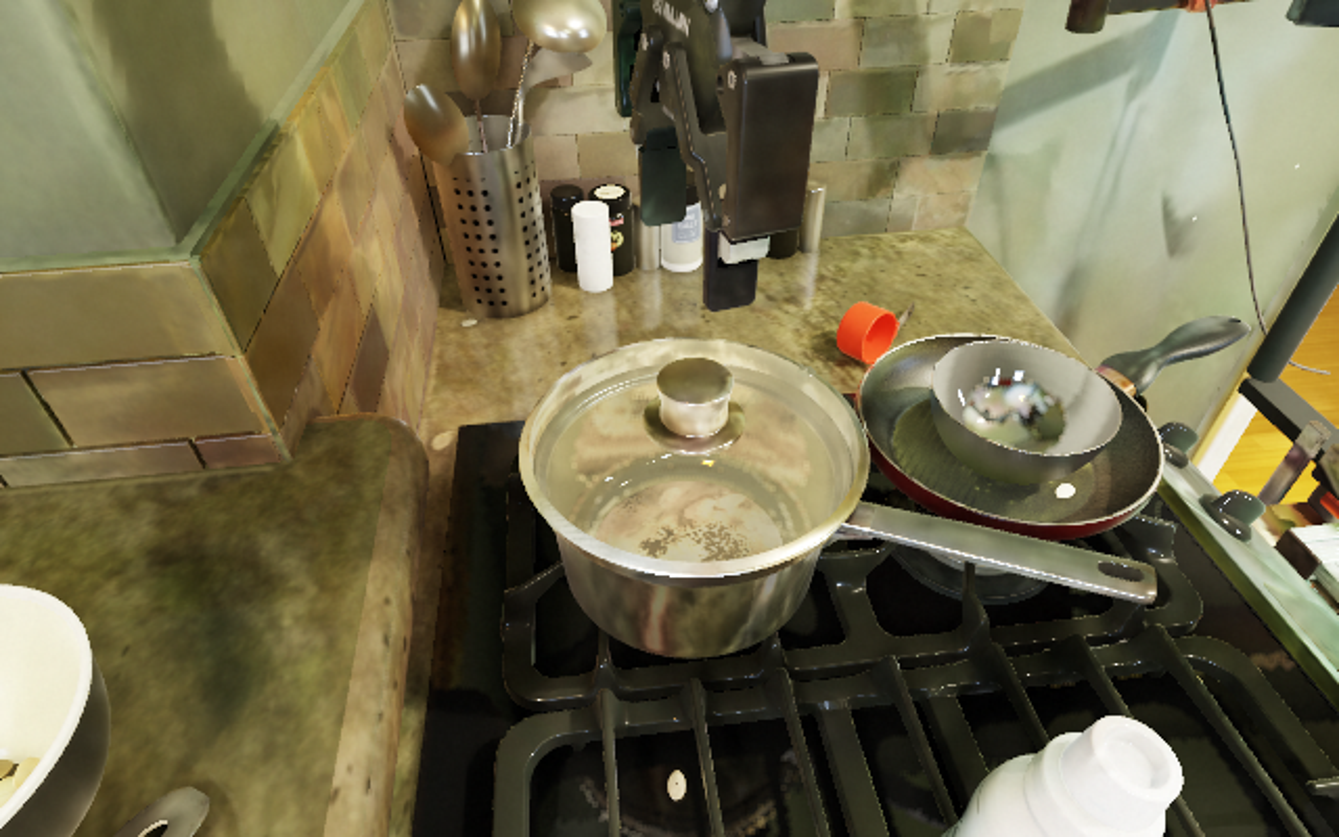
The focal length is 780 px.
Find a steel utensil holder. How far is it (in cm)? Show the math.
Pixel: (509, 245)
Edges: (446, 222), (541, 210)
Apparent size = sqrt((541 - 446)^2 + (222 - 210)^2) = 96 px
Physical size ≈ 9.3 cm
Distance from the camera = focal length * physical size / apparent size = 780 * 9.3 / 96 = 75.6 cm
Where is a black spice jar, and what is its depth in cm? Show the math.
Pixel: (622, 243)
Edges: (605, 184), (633, 268)
Apparent size = sqrt((633 - 605)^2 + (268 - 184)^2) = 89 px
Physical size ≈ 9.6 cm
Distance from the camera = focal length * physical size / apparent size = 780 * 9.6 / 89 = 84.1 cm
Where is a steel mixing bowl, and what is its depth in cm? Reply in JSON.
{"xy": [1051, 398], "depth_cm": 57.2}
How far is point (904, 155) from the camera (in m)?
0.891
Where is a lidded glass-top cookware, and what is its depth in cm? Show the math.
Pixel: (699, 484)
Edges: (518, 462), (869, 462)
Apparent size = 869 - 518 = 351 px
Physical size ≈ 18.7 cm
Distance from the camera = focal length * physical size / apparent size = 780 * 18.7 / 351 = 41.6 cm
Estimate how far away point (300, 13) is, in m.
0.526
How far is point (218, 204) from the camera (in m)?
0.369
